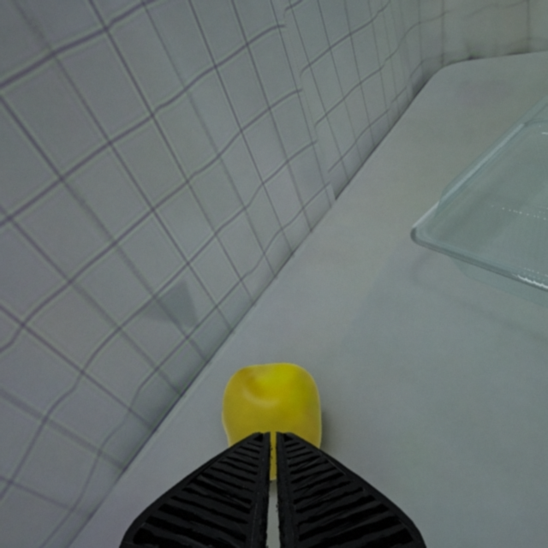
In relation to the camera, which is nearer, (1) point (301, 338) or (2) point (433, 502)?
(2) point (433, 502)

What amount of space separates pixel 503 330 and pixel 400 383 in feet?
0.316

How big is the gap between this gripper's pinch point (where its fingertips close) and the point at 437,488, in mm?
197

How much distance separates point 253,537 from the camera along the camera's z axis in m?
0.077

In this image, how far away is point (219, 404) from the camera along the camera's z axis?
0.366 metres

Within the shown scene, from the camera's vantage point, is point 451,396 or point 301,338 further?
point 301,338

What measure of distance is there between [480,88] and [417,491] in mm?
611

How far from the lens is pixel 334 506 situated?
0.279ft

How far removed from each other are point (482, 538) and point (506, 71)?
2.207 feet

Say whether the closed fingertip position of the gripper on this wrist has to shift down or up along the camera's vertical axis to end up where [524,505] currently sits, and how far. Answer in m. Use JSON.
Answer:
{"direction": "down", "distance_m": 0.088}

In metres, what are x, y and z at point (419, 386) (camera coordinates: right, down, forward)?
(0.117, 0.091, 0.313)

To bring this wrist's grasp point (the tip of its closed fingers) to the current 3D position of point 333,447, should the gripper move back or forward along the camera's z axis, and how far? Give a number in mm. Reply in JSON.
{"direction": "forward", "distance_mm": 178}

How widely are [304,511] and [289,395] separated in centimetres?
17.6

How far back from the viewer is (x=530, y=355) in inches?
11.85

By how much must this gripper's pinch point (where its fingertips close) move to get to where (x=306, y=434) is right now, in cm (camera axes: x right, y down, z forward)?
(2.2, 5.5, 13.8)

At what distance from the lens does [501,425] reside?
0.900ft

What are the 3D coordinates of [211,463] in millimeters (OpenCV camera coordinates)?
(-16, 50, 102)

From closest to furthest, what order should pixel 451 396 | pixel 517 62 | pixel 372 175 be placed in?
1. pixel 451 396
2. pixel 372 175
3. pixel 517 62

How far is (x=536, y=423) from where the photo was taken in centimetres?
26.8

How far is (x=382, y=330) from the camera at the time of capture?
0.362 meters

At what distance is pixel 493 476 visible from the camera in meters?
0.255

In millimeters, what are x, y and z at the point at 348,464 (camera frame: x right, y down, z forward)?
(56, 142, 290)

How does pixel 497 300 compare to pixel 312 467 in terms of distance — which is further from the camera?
pixel 497 300

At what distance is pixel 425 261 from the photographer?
0.404 m

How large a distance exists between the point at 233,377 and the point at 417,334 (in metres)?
0.173

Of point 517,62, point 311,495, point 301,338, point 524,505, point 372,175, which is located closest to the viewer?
point 311,495

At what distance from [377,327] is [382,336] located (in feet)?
0.039
